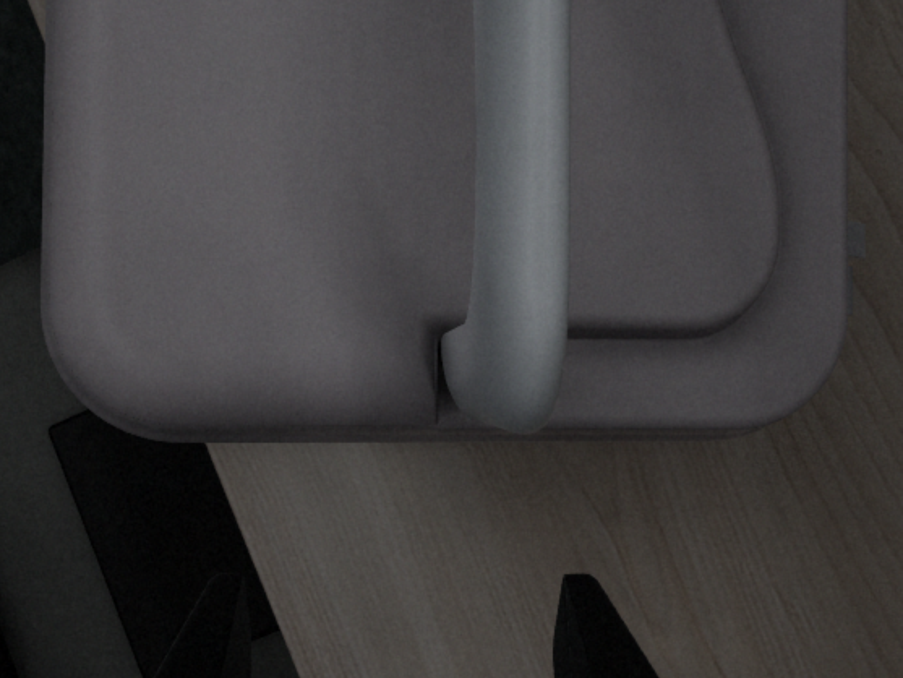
the point at column 654, row 318 left/right of gripper: right
gap fingertips the point at column 184, row 404: 9 centimetres
the point at column 654, row 318 forward distance from tips along the tool axis: 9 centimetres
the point at column 359, row 424 from gripper fingertips: 9 centimetres
